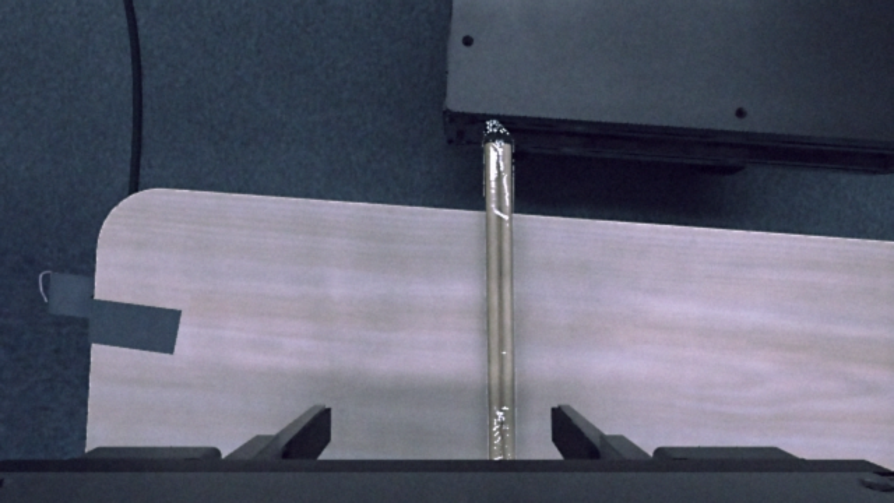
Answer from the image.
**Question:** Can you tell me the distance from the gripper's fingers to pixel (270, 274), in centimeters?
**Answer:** That's about 10 cm.

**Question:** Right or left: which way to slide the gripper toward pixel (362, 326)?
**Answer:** That's left.

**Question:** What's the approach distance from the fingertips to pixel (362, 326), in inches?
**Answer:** Roughly 1 in ahead of the tips.

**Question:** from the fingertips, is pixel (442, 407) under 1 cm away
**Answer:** No

